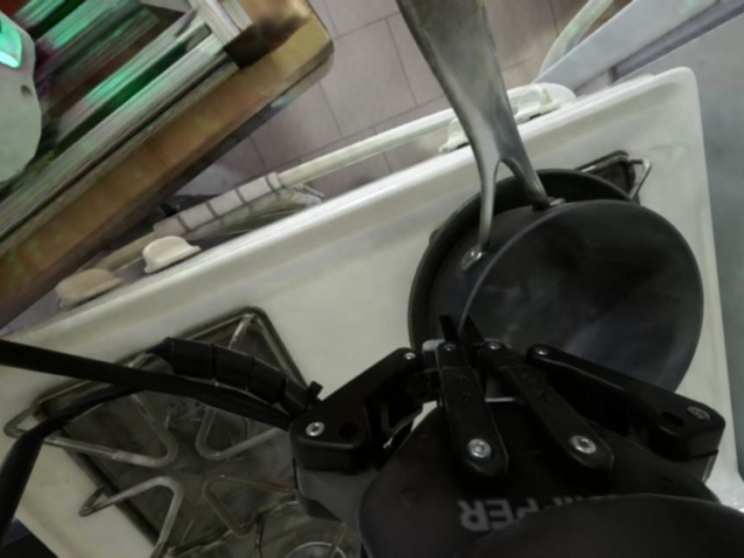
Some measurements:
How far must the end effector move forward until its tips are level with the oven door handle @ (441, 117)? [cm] 26.6 cm
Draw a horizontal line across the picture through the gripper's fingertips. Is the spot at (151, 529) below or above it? below
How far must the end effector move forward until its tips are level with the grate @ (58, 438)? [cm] 5.0 cm
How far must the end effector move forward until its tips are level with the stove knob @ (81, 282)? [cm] 14.0 cm
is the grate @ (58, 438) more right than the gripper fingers no
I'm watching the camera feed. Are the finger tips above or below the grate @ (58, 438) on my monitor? above
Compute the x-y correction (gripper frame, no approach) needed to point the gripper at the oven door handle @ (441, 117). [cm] right 3.0 cm, up 18.4 cm
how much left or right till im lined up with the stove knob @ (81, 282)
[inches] left 14.0 in
